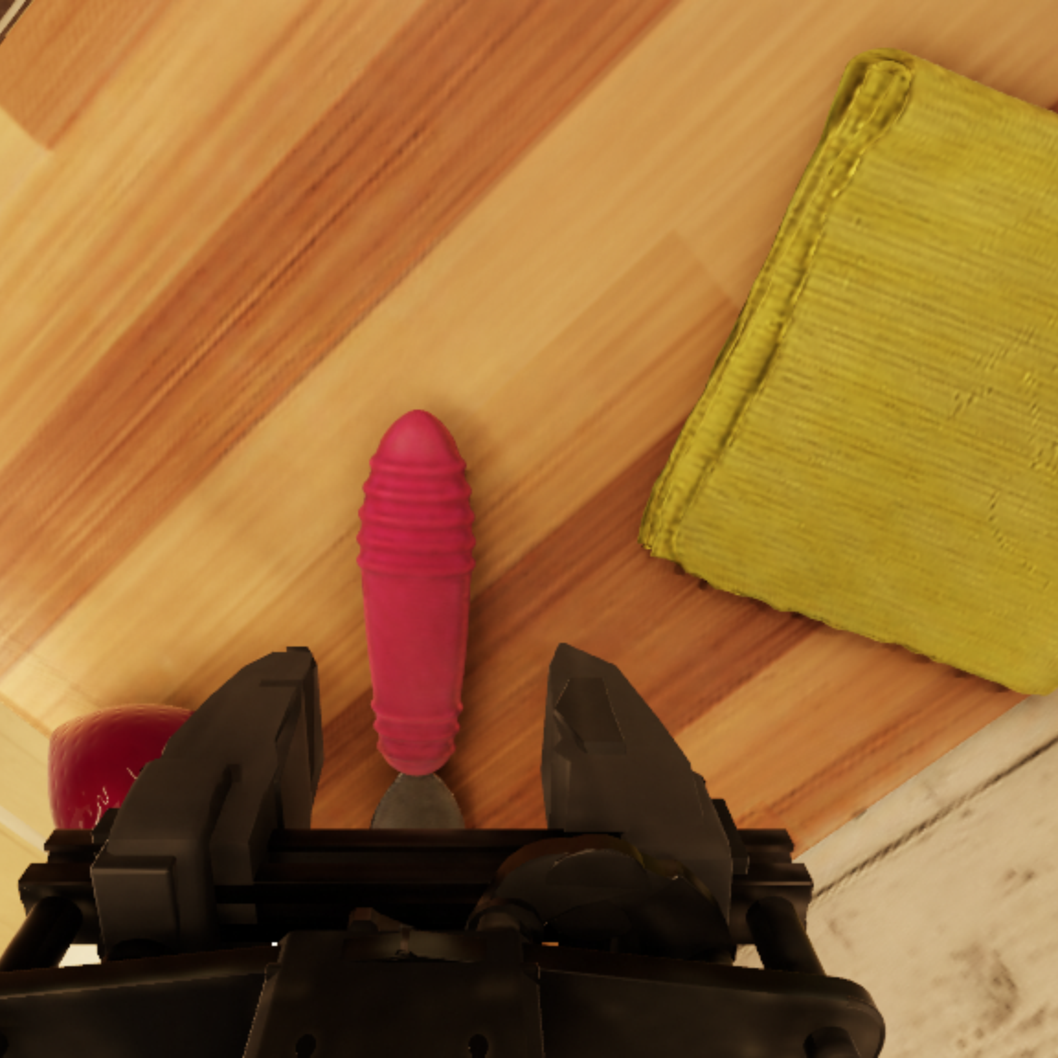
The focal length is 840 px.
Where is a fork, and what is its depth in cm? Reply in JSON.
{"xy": [408, 618], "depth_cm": 17.0}
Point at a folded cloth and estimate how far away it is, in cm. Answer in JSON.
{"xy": [1011, 489], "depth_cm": 17.0}
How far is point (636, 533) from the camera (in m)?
0.18
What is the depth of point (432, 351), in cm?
16.8
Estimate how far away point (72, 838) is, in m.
0.11
